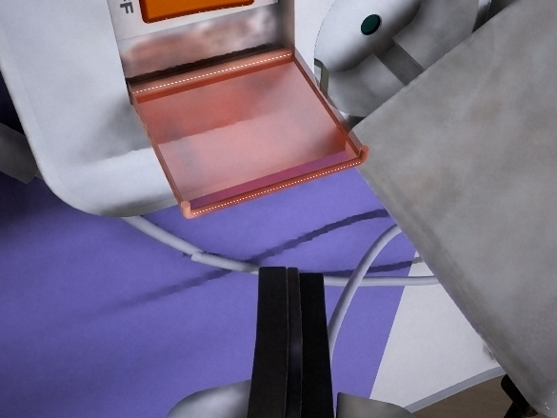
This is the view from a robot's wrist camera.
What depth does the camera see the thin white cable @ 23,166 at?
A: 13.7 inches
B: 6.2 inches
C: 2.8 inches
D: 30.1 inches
B
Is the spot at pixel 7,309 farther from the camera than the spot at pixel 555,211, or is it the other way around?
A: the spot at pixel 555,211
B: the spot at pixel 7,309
B
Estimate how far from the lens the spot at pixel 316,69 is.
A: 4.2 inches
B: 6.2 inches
B
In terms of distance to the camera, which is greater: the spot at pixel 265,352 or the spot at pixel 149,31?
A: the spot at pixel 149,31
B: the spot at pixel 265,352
A
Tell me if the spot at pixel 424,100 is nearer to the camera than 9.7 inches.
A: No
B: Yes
B
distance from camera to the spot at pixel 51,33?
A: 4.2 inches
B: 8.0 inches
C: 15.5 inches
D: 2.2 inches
A
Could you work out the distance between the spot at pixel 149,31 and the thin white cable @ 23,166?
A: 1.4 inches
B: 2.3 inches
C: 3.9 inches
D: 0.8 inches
B
